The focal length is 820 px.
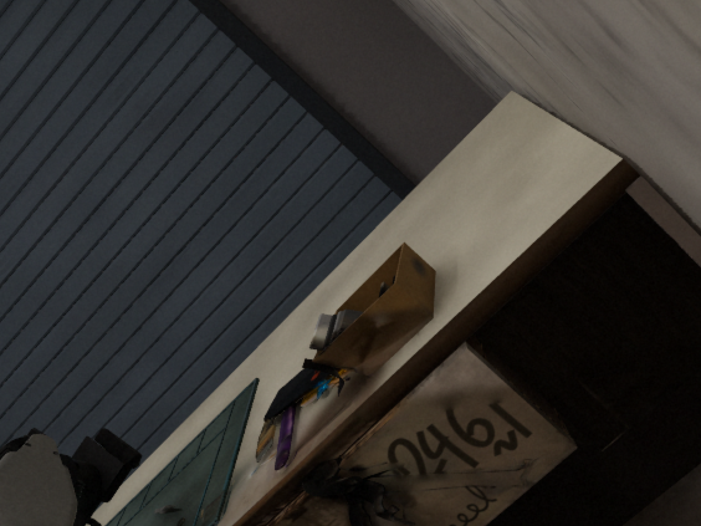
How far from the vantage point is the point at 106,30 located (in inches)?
101.38

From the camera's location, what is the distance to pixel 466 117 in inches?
105.66

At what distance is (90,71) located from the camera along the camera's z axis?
2616 millimetres

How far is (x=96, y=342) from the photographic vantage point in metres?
2.915

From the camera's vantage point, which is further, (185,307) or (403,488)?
(185,307)

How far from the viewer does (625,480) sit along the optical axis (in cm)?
144.9

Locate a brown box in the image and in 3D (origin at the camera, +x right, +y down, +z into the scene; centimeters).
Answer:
(382,338), at (3.3, 7.8, 84.2)

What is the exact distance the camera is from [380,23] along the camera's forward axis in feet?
8.503

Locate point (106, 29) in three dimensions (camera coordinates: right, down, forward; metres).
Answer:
(-0.770, -0.737, 2.574)

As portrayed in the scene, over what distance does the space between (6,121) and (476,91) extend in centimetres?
153.6

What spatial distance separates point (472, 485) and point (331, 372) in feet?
0.602

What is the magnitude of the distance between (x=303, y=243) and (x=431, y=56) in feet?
2.438

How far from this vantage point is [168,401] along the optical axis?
298.2 cm

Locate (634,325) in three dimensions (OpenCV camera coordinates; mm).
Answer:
(273, 60, 793)

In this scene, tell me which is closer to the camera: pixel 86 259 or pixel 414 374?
pixel 414 374

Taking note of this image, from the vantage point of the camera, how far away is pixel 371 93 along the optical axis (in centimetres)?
266.0

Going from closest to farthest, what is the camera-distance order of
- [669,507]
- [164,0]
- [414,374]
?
[414,374] < [669,507] < [164,0]

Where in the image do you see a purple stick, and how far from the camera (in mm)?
(285,424), 935 mm

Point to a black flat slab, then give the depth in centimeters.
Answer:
[287, 394], 99.4 centimeters

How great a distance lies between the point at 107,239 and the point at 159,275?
8.47 inches
